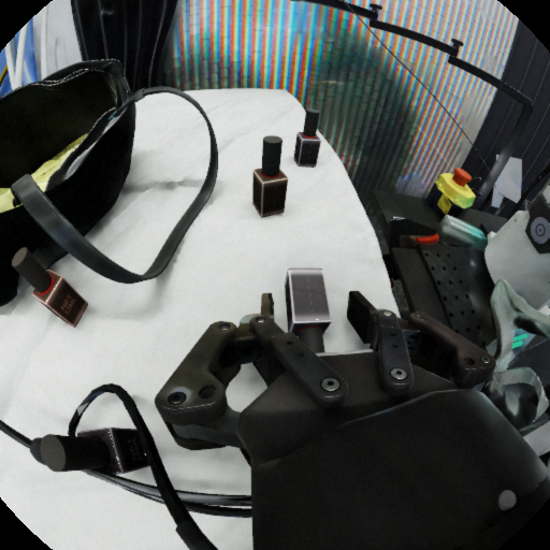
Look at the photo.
Prompt: Is the emergency stop button at column 451, row 203 left or right of the gripper, and by how much? Use metres.
Response: right 0.333

Prompt: hand lined up w/ the surface at column 295, row 258 to within 0.049 m?
Response: Yes.

Prompt: Which way is the black strap at column 91, row 104 from the fingertips, left or right, and how far? Use metres.
Response: left 0.272

Prompt: by how far is the black strap at column 91, row 104 above or below the gripper axis in the wrist cam image
Use metres.
Response: up 0.230

Prompt: What would it take, sideways and vertically, for the arm to point at the surface at column 285, row 304? Use metres.
Response: left 0.016; down 0.009

Prompt: What's the distance from the claw tips to the surface at column 70, row 89? Use metres. Digits only.
Response: 0.368

